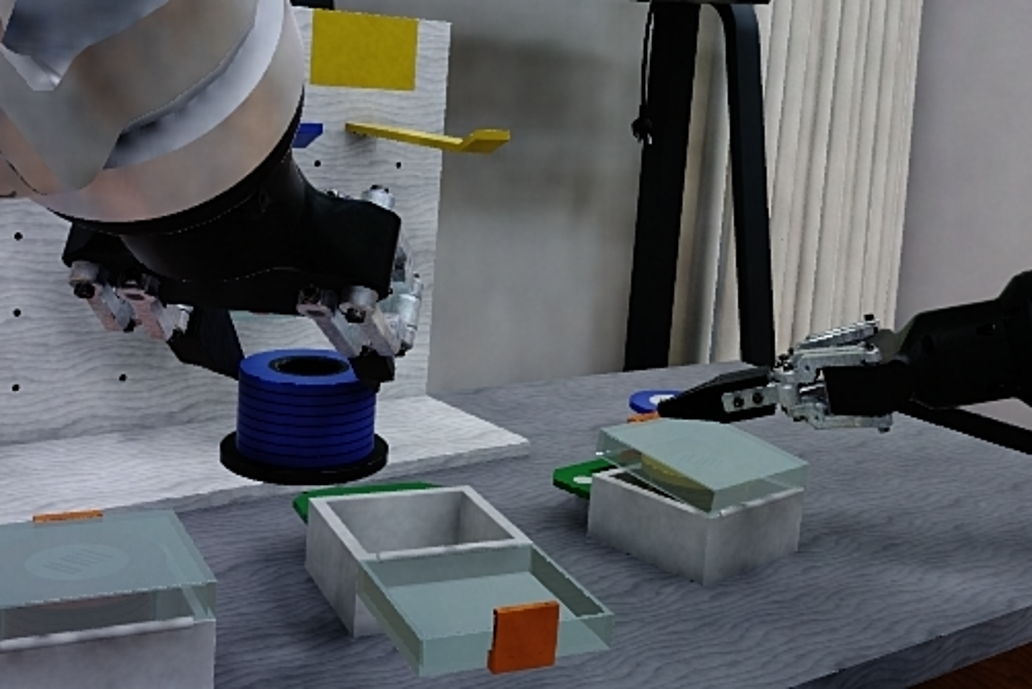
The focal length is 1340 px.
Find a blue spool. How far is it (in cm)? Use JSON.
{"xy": [290, 441], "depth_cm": 46.4}
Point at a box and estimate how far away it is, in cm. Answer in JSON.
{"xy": [416, 587], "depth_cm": 53.7}
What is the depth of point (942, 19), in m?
1.904
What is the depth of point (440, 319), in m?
1.620
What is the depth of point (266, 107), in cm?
28.7
